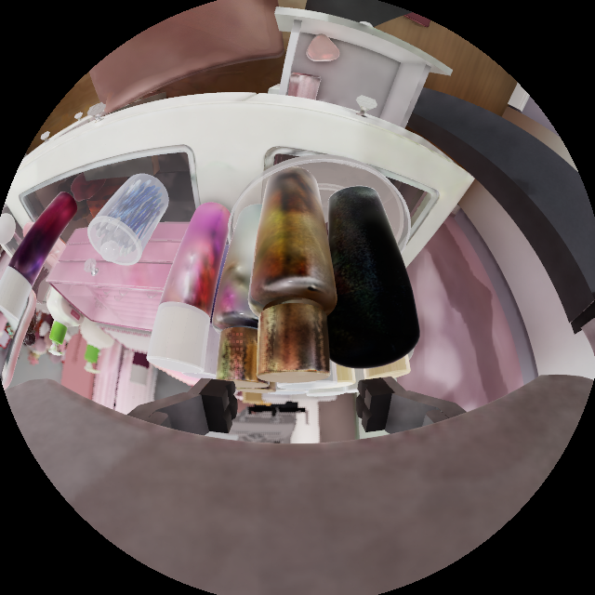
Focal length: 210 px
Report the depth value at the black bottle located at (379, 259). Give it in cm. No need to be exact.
15 cm.
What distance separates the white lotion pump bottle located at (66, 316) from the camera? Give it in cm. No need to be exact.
20 cm.
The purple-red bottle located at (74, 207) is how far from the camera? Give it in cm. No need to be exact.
16 cm.
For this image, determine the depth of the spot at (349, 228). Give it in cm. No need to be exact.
17 cm.
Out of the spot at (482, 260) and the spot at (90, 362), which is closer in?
The spot at (90, 362).
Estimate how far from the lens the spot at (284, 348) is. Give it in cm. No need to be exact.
10 cm.
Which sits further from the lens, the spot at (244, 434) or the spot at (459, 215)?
The spot at (459, 215).
